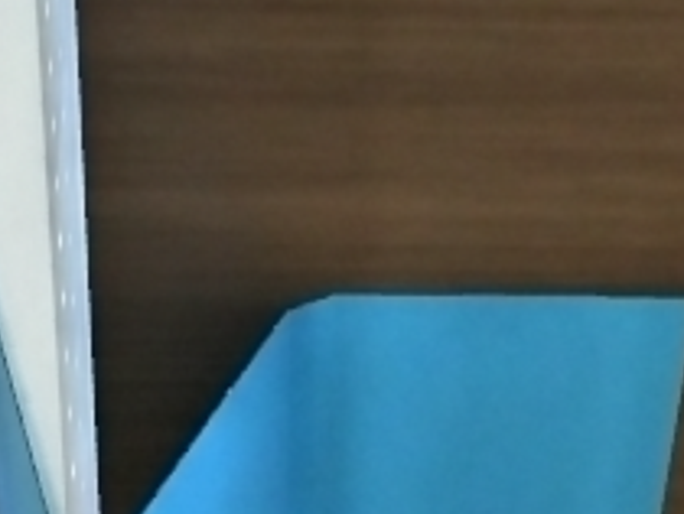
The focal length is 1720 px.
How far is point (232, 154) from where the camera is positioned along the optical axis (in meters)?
0.14

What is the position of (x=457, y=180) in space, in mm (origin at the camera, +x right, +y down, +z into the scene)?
(9, -6, 141)

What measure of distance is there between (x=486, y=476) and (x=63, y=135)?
0.07m

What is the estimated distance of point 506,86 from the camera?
0.14m

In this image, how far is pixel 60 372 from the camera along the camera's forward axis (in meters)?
0.11

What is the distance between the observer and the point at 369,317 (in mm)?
147

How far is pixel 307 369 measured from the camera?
0.485 ft

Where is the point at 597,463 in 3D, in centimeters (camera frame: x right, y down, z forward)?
(2.3, 1.9, 15.6)

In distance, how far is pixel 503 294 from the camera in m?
0.15

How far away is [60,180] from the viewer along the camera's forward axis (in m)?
0.10

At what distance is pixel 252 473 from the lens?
143 mm

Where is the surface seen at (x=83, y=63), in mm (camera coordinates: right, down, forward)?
(-20, -15, 134)

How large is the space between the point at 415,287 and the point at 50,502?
1.61 inches

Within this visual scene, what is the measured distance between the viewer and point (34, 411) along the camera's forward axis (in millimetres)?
118
